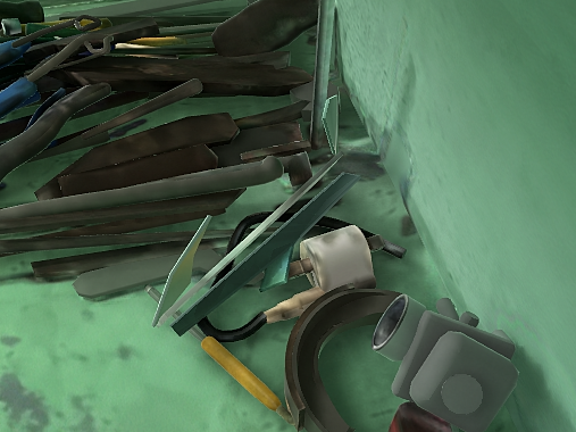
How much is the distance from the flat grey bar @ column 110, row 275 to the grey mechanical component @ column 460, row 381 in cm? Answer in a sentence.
The actual distance between the flat grey bar @ column 110, row 275 and the grey mechanical component @ column 460, row 381 is close to 24.5 centimetres.

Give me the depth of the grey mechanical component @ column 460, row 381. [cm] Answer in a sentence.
Measured from the camera, the grey mechanical component @ column 460, row 381 is 34.8 centimetres away.

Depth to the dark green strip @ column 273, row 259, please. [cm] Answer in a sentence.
The distance between the camera and the dark green strip @ column 273, row 259 comes out to 46.3 centimetres.

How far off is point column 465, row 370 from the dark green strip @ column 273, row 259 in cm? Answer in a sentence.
The 3D distance between the dark green strip @ column 273, row 259 and point column 465, row 370 comes to 15.9 centimetres.

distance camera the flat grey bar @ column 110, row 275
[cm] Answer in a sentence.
From where the picture was taken, the flat grey bar @ column 110, row 275 is about 46.9 centimetres away.

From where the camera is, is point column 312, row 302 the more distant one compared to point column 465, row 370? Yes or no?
Yes.

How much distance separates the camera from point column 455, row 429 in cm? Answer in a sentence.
The camera is separated from point column 455, row 429 by 40.2 centimetres.

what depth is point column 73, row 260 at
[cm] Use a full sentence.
The distance between the camera and point column 73, row 260 comes out to 47.5 centimetres.

